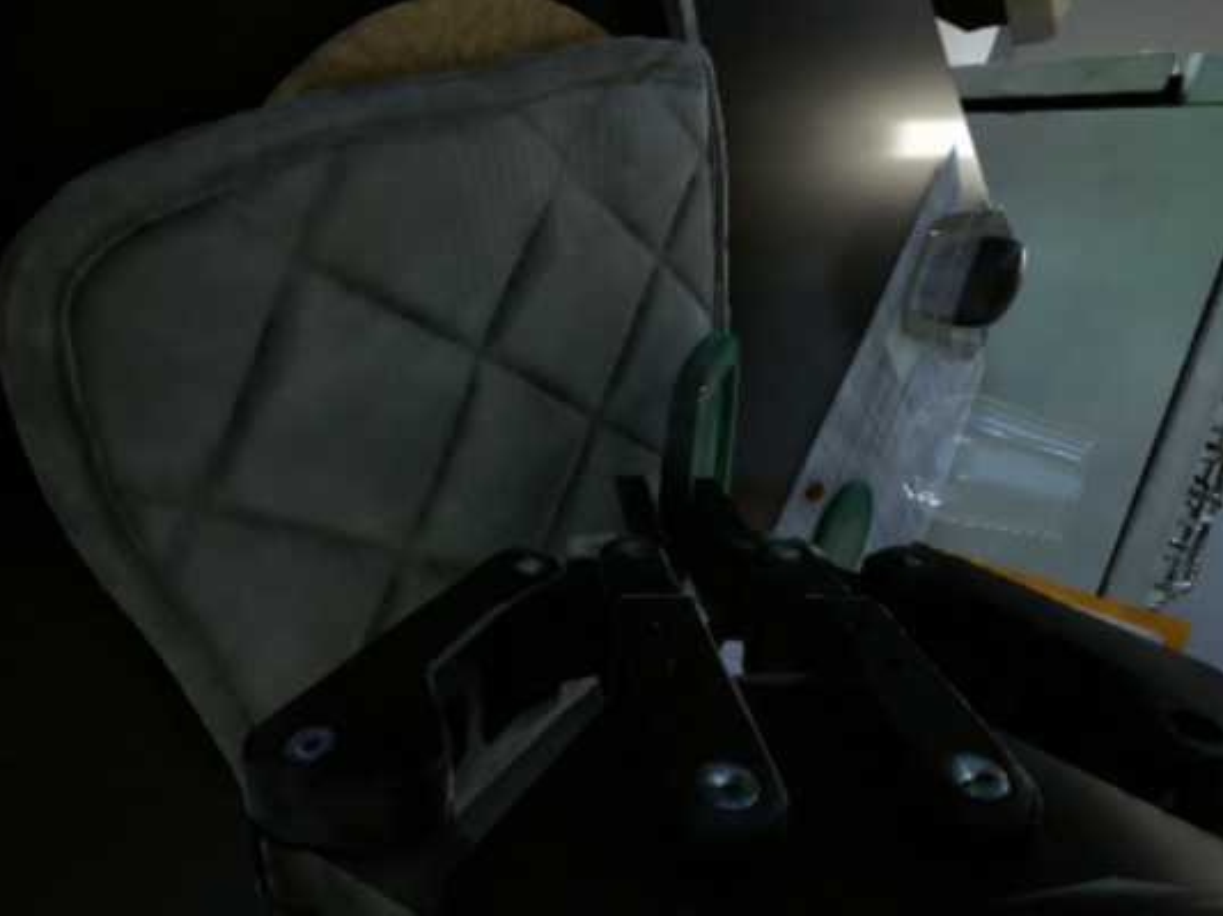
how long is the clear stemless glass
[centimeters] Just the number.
12

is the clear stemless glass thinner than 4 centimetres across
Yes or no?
No

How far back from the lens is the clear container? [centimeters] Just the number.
41

